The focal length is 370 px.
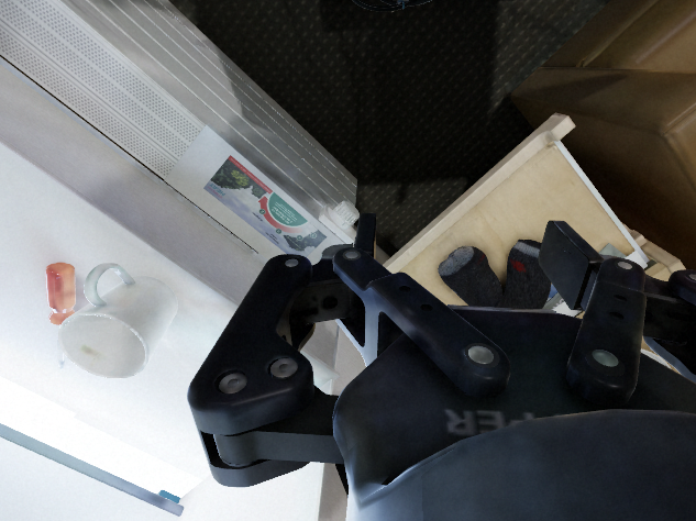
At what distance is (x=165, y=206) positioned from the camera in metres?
0.594

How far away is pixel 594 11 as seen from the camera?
0.946 meters

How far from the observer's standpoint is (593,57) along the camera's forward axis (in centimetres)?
73.1

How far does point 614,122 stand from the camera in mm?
553

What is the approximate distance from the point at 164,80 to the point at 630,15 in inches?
36.93

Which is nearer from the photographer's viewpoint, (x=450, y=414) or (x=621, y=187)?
(x=450, y=414)

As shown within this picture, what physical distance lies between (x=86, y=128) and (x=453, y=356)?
2.253 feet

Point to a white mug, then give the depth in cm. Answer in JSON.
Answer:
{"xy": [114, 336], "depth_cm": 50.1}

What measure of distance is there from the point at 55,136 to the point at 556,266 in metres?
0.637

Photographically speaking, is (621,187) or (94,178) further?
(621,187)

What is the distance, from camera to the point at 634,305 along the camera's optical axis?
8.6 cm

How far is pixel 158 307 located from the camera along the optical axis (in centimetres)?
47.6

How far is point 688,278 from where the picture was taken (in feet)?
0.339

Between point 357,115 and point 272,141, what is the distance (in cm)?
46.9

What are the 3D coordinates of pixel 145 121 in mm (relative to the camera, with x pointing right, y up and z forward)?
(-297, 208, 569)

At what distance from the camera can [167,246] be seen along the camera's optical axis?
1.774 feet

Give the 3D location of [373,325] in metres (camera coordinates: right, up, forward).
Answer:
(0.008, -0.018, 0.103)

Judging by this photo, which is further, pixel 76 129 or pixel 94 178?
pixel 76 129
